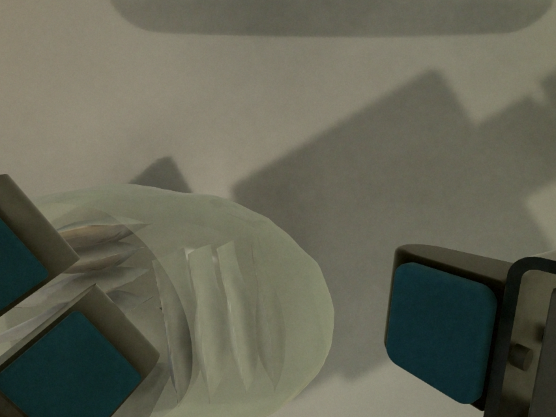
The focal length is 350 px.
camera to point (146,390) distance pls

Approximately 15.3 centimeters.

Tell me if point (396,282) is nearer to the camera than 4 centimeters.

No.

distance camera point (422,295)

Approximately 6.7 centimeters.

Which is farther out, point (113,298) or point (6,213)?

Point (113,298).

Camera distance of point (50,291)?

Approximately 13.9 centimeters.

